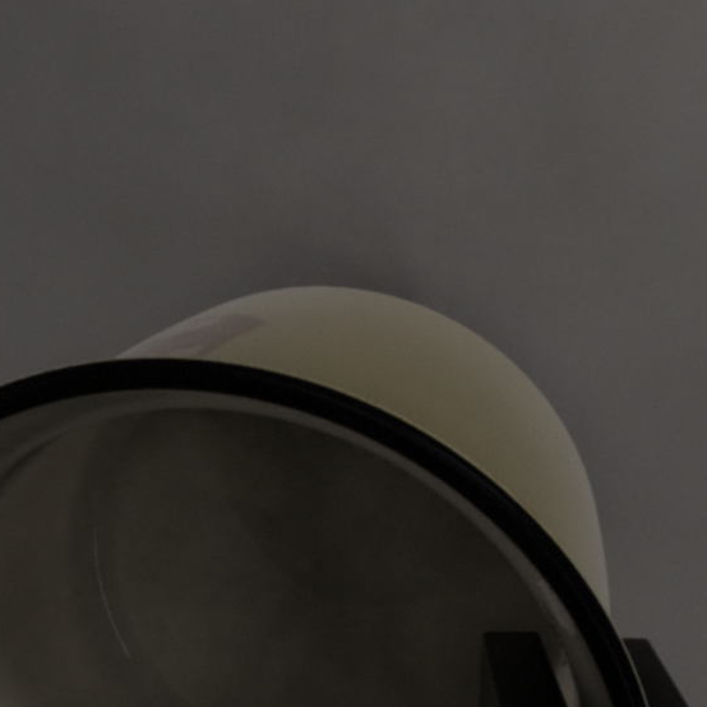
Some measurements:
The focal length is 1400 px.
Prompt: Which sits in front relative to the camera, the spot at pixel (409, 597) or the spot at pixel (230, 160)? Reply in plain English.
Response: Looks like the spot at pixel (409, 597).

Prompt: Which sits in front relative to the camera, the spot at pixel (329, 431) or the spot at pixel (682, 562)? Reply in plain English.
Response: Looks like the spot at pixel (329, 431).

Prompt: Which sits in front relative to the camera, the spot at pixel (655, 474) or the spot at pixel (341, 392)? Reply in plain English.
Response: Looks like the spot at pixel (341, 392).

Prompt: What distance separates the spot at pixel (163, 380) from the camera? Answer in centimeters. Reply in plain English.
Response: Somewhere near 13.4 cm.

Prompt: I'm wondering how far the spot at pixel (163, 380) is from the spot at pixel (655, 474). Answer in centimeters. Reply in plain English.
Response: ~14.5 cm

